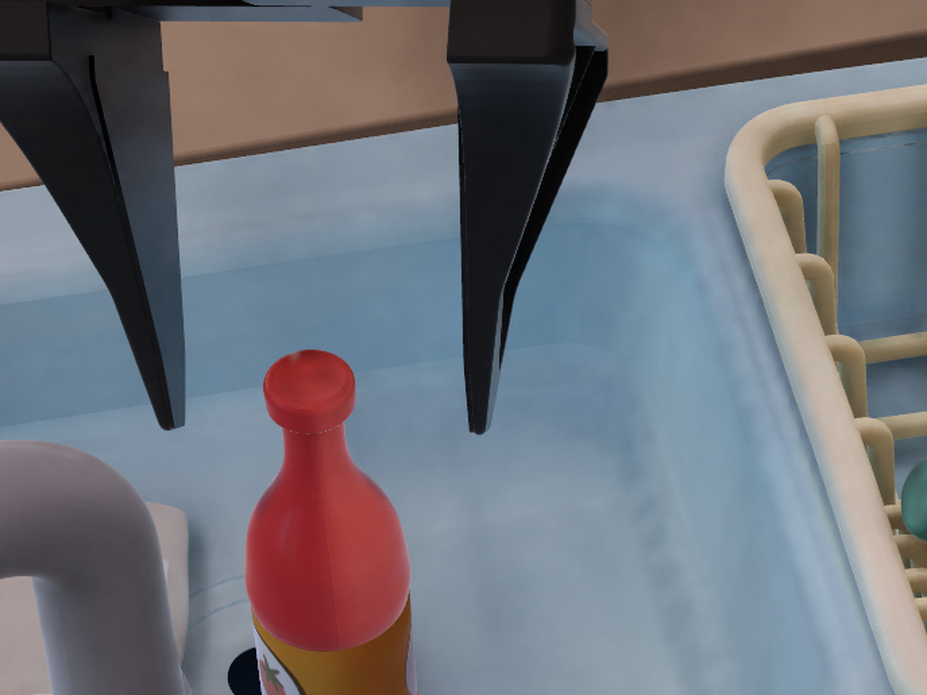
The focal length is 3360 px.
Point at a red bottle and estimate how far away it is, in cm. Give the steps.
Location: (320, 661)
Edge pixels: (245, 585), (410, 567)
Apparent size = sqrt((410 - 245)**2 + (585 - 567)**2) = 166 px
Physical size ~ 3.2 cm
Depth = focal length * physical size / apparent size = 3360 * 3.2 / 166 = 64.8 cm
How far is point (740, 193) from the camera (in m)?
0.73
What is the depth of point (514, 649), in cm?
72.3
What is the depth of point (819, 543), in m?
0.67
